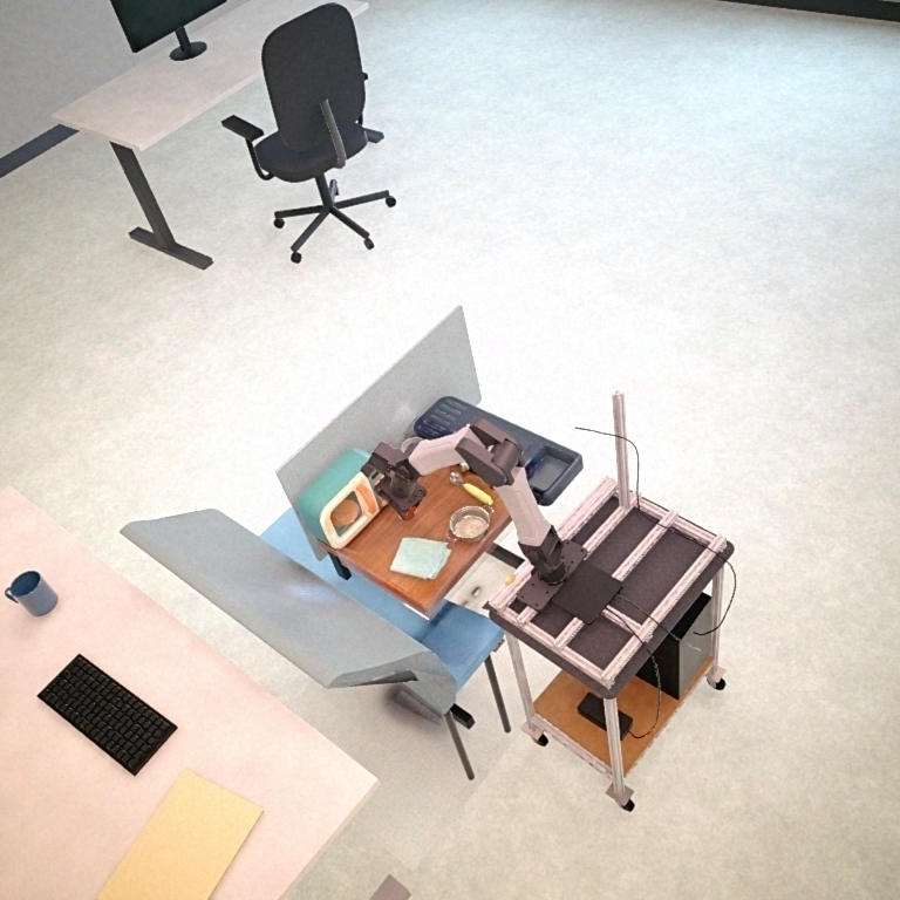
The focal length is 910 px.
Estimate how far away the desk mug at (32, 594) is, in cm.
221.0
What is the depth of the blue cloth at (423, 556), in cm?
234.0
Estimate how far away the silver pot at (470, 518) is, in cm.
229.9
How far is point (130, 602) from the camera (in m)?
2.263
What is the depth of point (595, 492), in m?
2.278
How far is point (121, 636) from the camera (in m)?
2.196
